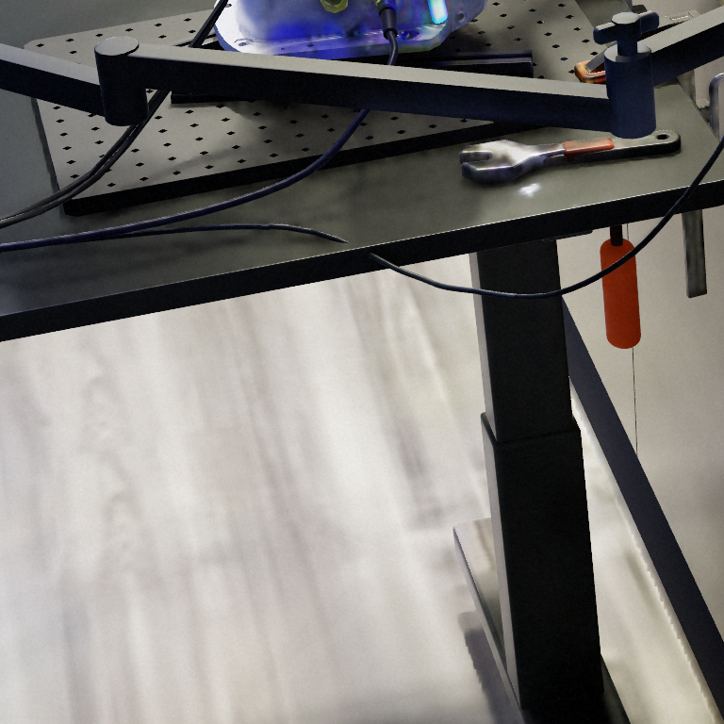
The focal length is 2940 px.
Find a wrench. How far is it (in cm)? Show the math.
Pixel: (493, 167)
Edge pixels: (460, 164), (680, 146)
Span in the image = sqrt((680 - 460)**2 + (164 - 146)**2) = 221 px
Actual span ~ 16.8 cm
Distance from the camera = focal length * actual span / span in the image = 2940 * 16.8 / 221 = 223.5 cm
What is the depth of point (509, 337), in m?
2.55
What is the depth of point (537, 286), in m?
2.53
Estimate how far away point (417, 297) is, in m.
3.64
